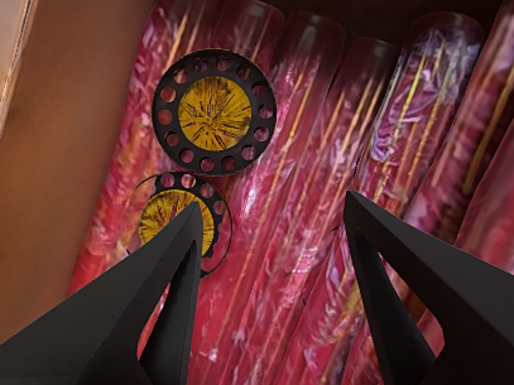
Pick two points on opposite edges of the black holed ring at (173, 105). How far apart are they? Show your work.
Real span ≈ 17.0 cm
Edge pixels: (214, 47), (214, 176)
Apparent span = 176 - 47 = 129 px
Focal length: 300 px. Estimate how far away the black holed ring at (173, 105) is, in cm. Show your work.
Distance = focal length * real span / apparent span = 300 * 17.0 / 129 = 39.5 cm
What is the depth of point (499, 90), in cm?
27.4
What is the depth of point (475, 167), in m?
0.274
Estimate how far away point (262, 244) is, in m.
0.423
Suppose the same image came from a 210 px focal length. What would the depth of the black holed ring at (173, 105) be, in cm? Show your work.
Distance = focal length * real span / apparent span = 210 * 17.0 / 129 = 27.7 cm
